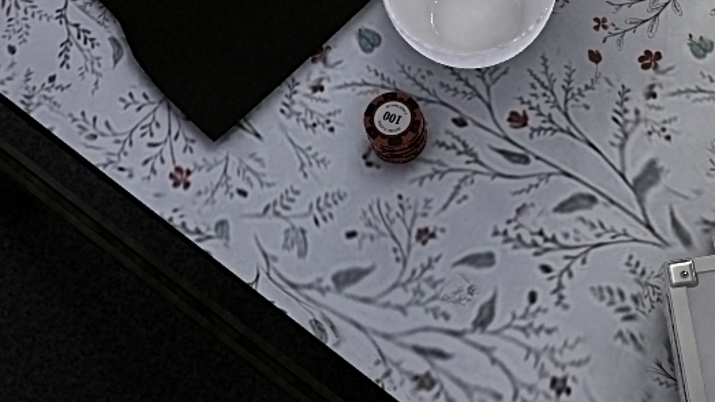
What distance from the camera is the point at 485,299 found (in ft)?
3.666

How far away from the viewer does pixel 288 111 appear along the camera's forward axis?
3.911ft

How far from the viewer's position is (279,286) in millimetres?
1142

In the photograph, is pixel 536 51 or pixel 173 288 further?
pixel 173 288

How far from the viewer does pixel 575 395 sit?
1083 mm

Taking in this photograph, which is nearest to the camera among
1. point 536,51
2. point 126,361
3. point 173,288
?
point 536,51

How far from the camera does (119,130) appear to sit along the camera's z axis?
1.207 metres

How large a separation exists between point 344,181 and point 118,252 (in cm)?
64.7

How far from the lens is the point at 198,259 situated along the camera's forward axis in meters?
1.990

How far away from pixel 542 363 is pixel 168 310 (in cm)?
94.3

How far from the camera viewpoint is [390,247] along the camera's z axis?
3.745 feet

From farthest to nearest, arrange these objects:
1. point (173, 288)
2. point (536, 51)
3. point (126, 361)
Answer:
1. point (126, 361)
2. point (173, 288)
3. point (536, 51)

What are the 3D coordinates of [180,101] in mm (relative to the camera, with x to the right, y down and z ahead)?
(-126, -71, 1198)

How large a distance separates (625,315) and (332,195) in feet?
0.722

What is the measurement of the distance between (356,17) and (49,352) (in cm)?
90.0

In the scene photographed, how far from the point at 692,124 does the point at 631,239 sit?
0.094m

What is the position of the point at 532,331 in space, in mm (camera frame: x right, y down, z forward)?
(116, 87, 1104)

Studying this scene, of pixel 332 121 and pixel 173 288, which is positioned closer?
pixel 332 121

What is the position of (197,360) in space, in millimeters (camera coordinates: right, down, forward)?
(-187, 186, 1943)

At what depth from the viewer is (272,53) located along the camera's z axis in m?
1.206

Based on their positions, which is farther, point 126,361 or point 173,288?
point 126,361

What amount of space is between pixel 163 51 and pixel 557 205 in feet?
1.018

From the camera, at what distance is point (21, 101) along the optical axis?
4.019 feet
